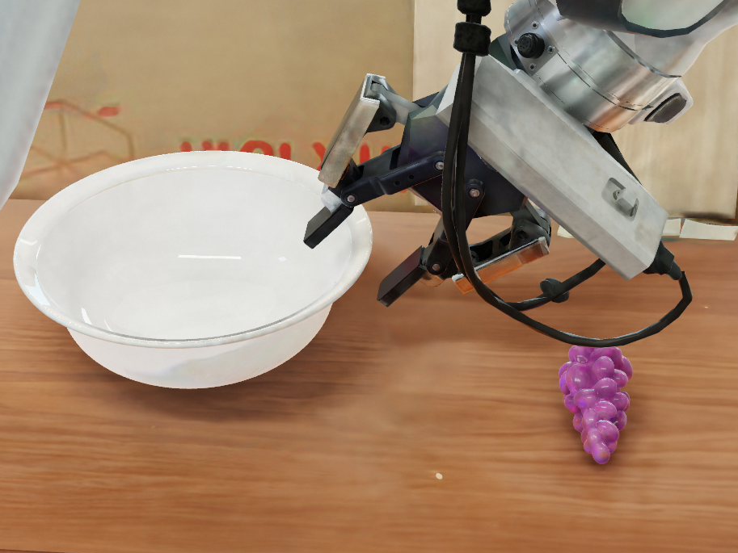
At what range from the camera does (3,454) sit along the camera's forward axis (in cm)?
96.8

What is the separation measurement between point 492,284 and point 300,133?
0.176 metres

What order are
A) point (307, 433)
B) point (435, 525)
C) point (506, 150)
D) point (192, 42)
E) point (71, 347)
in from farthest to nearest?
point (192, 42) → point (71, 347) → point (307, 433) → point (435, 525) → point (506, 150)

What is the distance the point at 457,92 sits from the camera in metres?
0.820

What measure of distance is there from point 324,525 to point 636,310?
26.6 centimetres

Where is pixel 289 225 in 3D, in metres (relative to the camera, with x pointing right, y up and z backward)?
(-0.049, 0.032, -1.080)

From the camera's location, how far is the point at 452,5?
1.119 meters

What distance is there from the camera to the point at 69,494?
0.940 meters

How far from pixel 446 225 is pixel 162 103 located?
1.261ft

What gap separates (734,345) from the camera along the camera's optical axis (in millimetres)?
1038

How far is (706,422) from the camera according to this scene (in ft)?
3.212

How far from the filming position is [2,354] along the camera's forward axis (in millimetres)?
1044

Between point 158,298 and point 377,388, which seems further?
point 158,298

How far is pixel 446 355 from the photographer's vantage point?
1.035m

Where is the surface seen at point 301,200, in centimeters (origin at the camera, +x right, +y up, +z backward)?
(-4.2, 4.7, -107.2)

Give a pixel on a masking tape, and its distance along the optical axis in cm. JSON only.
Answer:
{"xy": [693, 228], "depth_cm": 113.4}

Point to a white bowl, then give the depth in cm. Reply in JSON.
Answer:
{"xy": [154, 302], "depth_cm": 107.4}

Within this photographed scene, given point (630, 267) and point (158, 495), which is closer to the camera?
point (630, 267)

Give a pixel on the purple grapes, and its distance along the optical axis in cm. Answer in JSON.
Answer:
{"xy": [609, 369], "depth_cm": 95.7}

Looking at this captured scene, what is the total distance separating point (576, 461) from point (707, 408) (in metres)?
0.090
